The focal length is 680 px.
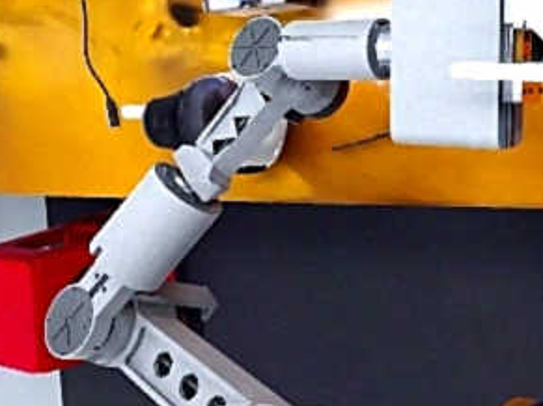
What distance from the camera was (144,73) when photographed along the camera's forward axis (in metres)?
1.037

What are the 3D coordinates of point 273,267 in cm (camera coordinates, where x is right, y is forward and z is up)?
(1.5, 194.3, -17.4)

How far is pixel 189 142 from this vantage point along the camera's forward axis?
2.814 feet

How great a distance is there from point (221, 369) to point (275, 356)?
1380 millimetres

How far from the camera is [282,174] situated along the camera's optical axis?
2.955ft

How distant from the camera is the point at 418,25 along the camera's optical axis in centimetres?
44.9

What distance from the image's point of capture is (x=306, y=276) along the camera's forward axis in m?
1.872

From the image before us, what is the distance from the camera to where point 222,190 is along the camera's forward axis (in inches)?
24.50

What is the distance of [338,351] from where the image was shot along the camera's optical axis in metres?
1.841

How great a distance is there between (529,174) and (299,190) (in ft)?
1.009

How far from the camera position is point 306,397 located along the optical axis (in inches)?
76.12

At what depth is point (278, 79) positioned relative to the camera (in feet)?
1.865

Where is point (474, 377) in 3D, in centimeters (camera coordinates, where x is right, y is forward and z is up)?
(48.0, 159.2, -41.3)

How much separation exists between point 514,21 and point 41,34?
931 millimetres

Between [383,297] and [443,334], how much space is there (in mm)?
180

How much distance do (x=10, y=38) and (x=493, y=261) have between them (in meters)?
1.053

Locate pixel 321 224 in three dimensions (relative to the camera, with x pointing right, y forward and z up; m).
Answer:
(0.137, 1.815, -0.055)
